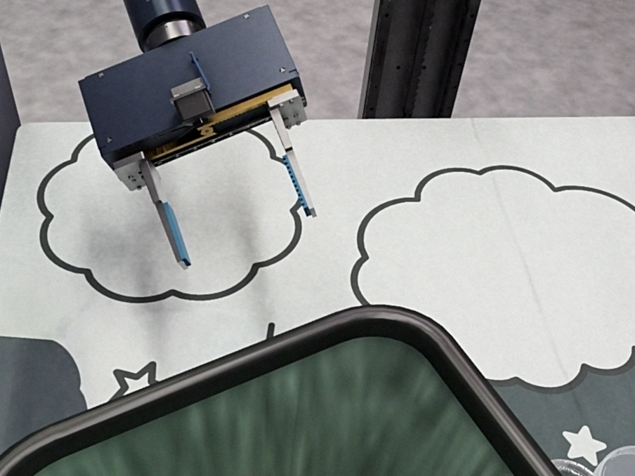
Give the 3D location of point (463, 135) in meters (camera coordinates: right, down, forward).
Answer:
(0.175, -0.123, 0.930)

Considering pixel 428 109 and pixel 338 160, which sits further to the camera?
pixel 428 109

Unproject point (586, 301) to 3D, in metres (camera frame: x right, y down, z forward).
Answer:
(0.265, 0.063, 0.769)

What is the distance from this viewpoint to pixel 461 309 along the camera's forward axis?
749 millimetres

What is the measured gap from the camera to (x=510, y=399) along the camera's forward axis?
68.6 cm

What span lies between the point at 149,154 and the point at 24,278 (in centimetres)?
22.7

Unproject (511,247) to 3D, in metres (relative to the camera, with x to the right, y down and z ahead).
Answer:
(0.202, 0.010, 0.811)

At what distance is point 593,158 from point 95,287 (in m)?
0.583

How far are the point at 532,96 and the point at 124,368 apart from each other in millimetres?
1842

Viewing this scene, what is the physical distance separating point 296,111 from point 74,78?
1719 millimetres

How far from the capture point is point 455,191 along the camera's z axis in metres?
0.862

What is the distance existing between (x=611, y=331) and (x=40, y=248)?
55.7 centimetres

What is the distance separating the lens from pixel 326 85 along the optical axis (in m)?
2.216

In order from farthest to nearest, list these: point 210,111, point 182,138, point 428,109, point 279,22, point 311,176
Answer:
point 279,22
point 428,109
point 311,176
point 182,138
point 210,111

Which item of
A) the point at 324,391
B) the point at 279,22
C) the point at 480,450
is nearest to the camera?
the point at 480,450

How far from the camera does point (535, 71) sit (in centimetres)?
234.3

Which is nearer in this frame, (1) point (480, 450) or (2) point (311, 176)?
(1) point (480, 450)

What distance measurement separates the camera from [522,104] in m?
2.228

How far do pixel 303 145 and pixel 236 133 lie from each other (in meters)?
0.289

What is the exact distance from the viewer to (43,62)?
7.176 feet

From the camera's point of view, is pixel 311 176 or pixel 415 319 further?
pixel 311 176

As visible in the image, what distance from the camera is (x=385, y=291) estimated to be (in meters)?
0.757

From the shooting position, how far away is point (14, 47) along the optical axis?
2223 millimetres
